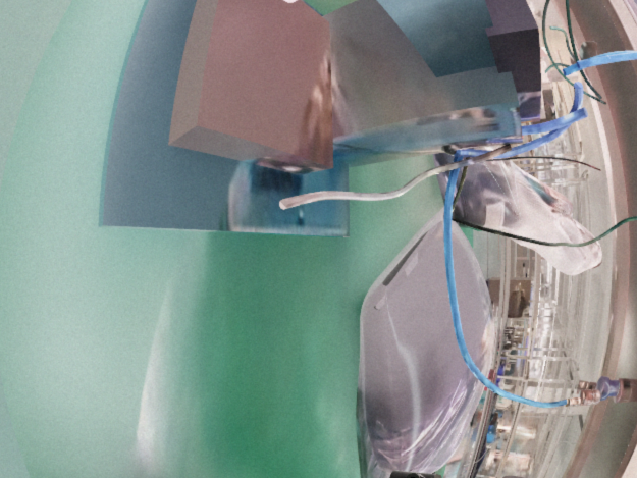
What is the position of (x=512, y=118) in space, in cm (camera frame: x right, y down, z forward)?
(13.7, -8.6, 17.3)

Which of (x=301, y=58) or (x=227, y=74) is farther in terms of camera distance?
(x=301, y=58)

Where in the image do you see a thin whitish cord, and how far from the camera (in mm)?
[344, 196], 225 mm

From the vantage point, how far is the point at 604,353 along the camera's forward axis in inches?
14.71

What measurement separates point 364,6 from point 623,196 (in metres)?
0.574

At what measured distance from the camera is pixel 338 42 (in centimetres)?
23.5

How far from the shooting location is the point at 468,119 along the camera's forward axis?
0.610 ft

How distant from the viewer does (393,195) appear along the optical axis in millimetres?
245

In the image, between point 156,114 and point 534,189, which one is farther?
point 534,189

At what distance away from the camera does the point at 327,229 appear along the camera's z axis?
0.922 feet

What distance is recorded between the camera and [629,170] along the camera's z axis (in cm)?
33.2

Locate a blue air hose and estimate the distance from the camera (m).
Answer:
(453, 289), 0.273 m

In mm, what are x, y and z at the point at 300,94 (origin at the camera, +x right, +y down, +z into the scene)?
(-13, -104, 200)

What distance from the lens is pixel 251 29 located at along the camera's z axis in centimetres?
16.3

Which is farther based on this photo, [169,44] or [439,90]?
[439,90]

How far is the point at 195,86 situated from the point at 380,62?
0.145 metres

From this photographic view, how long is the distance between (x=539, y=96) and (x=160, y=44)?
27.0cm

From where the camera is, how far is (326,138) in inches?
8.79

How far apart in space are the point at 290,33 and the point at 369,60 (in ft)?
0.220
